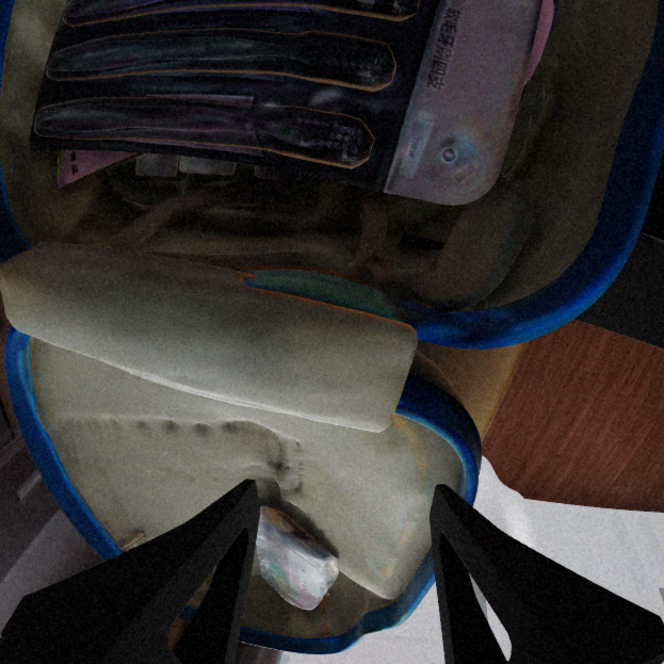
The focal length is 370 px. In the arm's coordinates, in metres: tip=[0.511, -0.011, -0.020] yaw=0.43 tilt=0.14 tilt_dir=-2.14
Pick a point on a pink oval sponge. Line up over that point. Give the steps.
Pink oval sponge: at (543, 38)
Going straight down, the gripper lands at: (358, 428)
Offset right in the image: about 0.065 m
Offset up in the image: about 0.156 m
Image right, in the arm's axes = (cos(yaw), sin(yaw)) = (cos(0.43), sin(0.43)) = (0.909, 0.417)
Image up, in the arm's axes = (-sin(yaw), cos(yaw)) = (-0.417, 0.909)
Move = offset right * image right + offset up * image up = 0.065 * (0.909, 0.417) + 0.156 * (-0.417, 0.909) = (-0.006, 0.169) m
New position = tip + move = (0.511, -0.011) + (-0.006, 0.169) = (0.505, 0.158) m
Length of the move = sqrt((-0.006)^2 + 0.169^2) = 0.169 m
Already lined up (within 0.02 m)? 0.169 >= 0.02, so no
